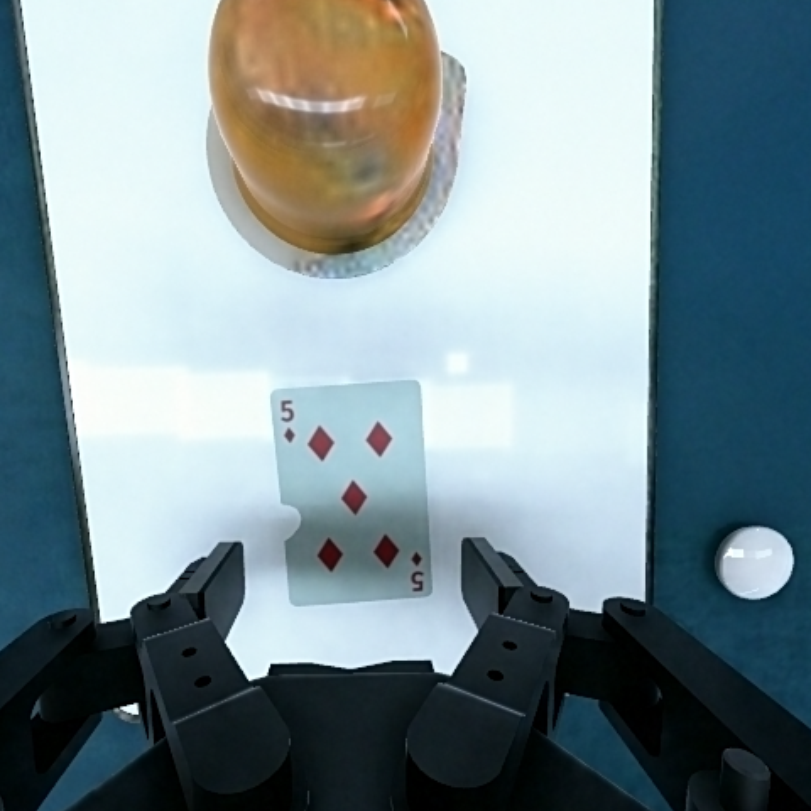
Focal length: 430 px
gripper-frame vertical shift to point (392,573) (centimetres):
down: 1.3
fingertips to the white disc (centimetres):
15.3
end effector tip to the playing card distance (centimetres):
2.2
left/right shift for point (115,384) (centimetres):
left: 8.8
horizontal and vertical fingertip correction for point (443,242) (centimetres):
right: 3.3, up: 11.3
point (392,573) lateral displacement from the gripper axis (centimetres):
right: 1.5
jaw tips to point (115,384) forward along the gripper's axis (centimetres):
2.1
